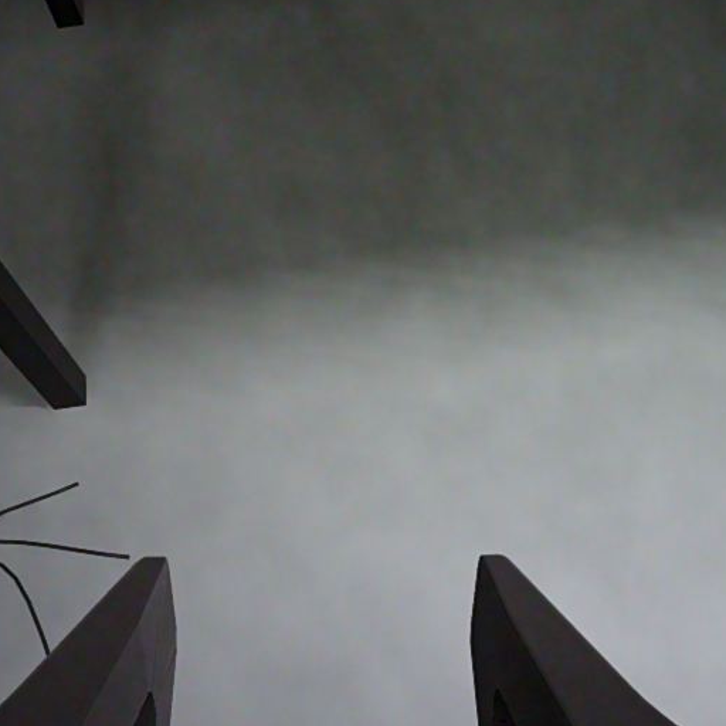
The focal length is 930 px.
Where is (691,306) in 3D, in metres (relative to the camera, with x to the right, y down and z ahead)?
(0.398, -0.068, 1.145)

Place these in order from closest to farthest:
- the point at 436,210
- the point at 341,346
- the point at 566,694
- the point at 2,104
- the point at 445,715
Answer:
the point at 566,694 → the point at 445,715 → the point at 341,346 → the point at 436,210 → the point at 2,104

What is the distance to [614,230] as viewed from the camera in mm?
1197

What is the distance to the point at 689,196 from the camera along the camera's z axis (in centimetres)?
121.4

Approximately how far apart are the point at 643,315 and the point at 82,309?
0.698 m

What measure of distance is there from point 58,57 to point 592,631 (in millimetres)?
1077

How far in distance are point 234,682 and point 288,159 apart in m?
0.683

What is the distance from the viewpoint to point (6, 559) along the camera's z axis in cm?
104.3

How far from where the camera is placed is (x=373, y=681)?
96.9cm

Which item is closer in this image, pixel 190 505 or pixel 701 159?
pixel 190 505

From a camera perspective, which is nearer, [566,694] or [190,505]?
[566,694]

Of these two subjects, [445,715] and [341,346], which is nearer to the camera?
[445,715]

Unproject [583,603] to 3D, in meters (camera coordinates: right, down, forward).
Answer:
(0.235, 0.257, 0.996)

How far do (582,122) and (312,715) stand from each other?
83.4 centimetres

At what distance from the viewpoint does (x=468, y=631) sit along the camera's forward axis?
38.87 inches

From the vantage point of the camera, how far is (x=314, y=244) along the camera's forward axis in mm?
1208

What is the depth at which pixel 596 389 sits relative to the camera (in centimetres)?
110.3

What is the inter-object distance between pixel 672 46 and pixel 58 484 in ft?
3.312

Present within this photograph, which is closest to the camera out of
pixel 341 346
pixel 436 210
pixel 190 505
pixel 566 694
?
pixel 566 694

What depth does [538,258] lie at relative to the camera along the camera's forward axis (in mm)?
1184

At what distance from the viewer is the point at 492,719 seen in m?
0.098

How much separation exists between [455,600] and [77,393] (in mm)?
499

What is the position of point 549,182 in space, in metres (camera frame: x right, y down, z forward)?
(0.243, -0.236, 1.234)
